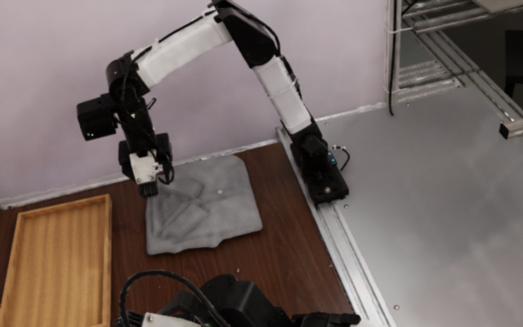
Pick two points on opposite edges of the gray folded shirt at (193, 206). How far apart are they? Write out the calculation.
Real size: about 24.2 cm
Opposite edges: (145, 216), (253, 195)
Size in pixels = sqrt((253 - 145)^2 + (216 - 195)^2) = 110 px
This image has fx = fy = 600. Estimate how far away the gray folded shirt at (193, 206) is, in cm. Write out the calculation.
Distance = focal length * real size / size in pixels = 600 * 24.2 / 110 = 132.0 cm
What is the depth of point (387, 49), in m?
1.455
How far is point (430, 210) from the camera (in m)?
1.258
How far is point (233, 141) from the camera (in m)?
1.550
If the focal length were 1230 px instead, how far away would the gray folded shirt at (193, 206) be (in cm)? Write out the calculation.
Distance = focal length * real size / size in pixels = 1230 * 24.2 / 110 = 270.6 cm
